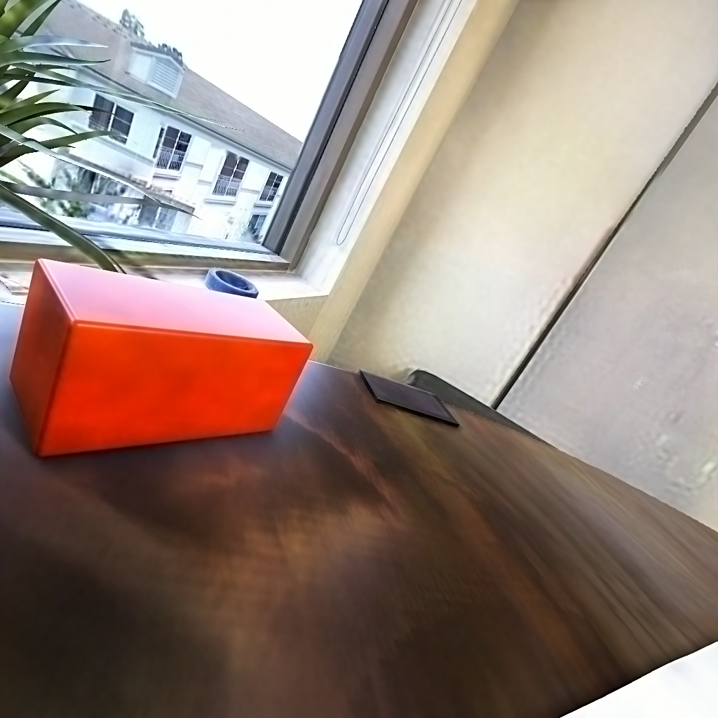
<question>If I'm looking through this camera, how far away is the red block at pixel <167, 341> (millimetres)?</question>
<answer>Roughly 88mm</answer>
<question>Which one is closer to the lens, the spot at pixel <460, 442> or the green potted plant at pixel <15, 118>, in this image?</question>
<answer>The spot at pixel <460, 442></answer>
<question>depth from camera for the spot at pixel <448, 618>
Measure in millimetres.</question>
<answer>Roughly 98mm</answer>
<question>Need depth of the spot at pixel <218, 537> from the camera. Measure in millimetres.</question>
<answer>Roughly 88mm</answer>
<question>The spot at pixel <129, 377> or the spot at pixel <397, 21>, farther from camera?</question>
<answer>The spot at pixel <397, 21></answer>
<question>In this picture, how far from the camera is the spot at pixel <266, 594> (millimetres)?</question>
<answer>Roughly 82mm</answer>
